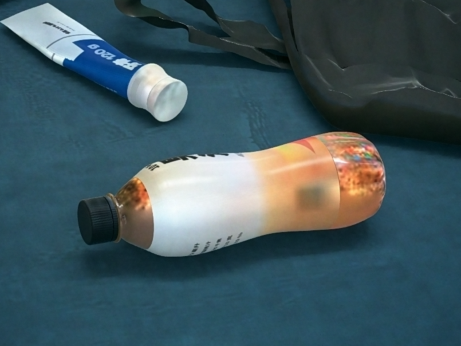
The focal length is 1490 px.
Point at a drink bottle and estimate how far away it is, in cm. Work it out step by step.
Position in the image: (231, 213)
Opposite edges: (117, 216), (385, 173)
Apparent size = √((385 − 117)² + (216 − 173)²) = 271 px
True size ≈ 18.8 cm
Distance = focal length × true size ÷ apparent size = 1490 × 18.8 ÷ 271 = 103.4 cm
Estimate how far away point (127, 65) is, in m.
1.150
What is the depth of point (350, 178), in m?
0.998
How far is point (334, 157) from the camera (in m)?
1.000
